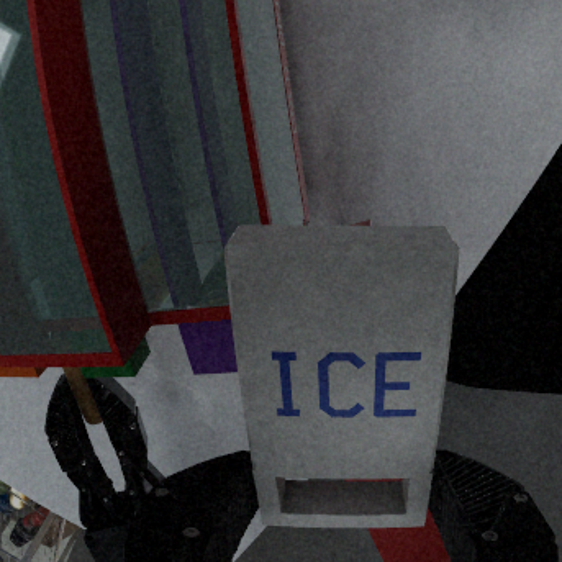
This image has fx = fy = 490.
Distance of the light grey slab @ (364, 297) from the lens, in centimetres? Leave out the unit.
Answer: 14.7
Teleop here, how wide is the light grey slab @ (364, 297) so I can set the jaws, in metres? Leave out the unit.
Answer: 0.069
